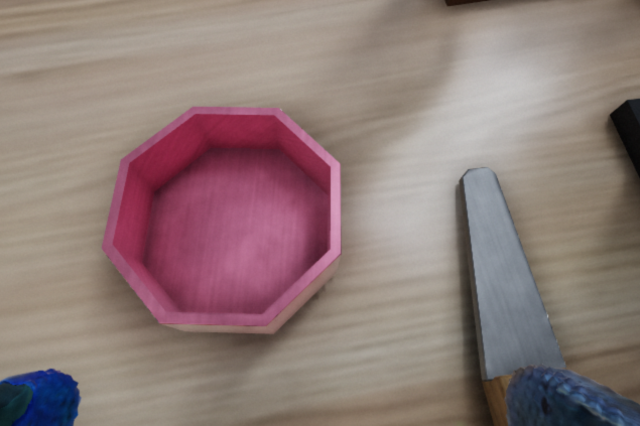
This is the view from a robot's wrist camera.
### What side-to-side motion aligns the claw with the pink octagonal container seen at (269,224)?
Approximately 0.9 cm left.

### Relative to the claw's center line in the wrist camera, how far up or down is the pink octagonal container?
Should be 0.3 cm up.

### What lateral offset do the fingertips have to make up to be aligned with pixel (432,419)?
From here, 3.9 cm right.

### Should the TCP slide left or right to align with pixel (220,188)?
I'm going with left.

